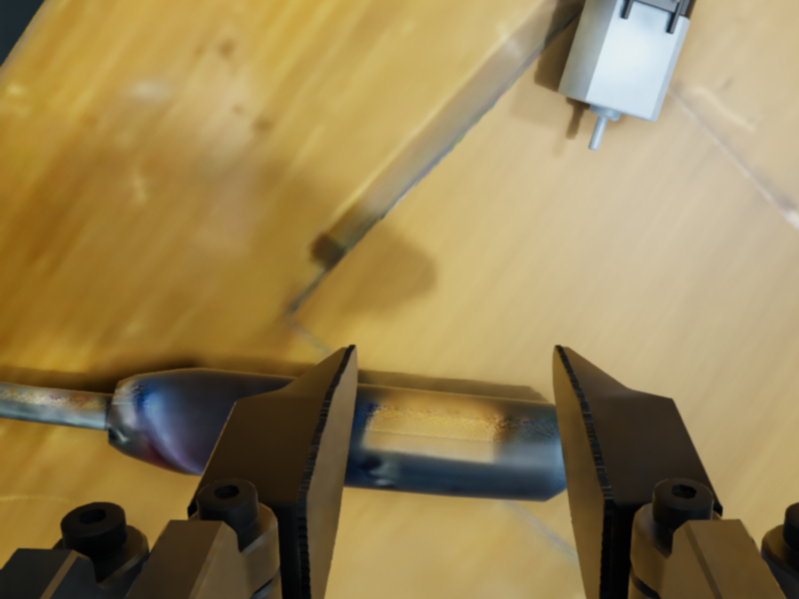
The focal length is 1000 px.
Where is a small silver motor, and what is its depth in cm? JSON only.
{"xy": [637, 68], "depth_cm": 18.7}
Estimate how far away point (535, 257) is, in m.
0.209
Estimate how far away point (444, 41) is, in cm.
19.6
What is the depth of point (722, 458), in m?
0.226
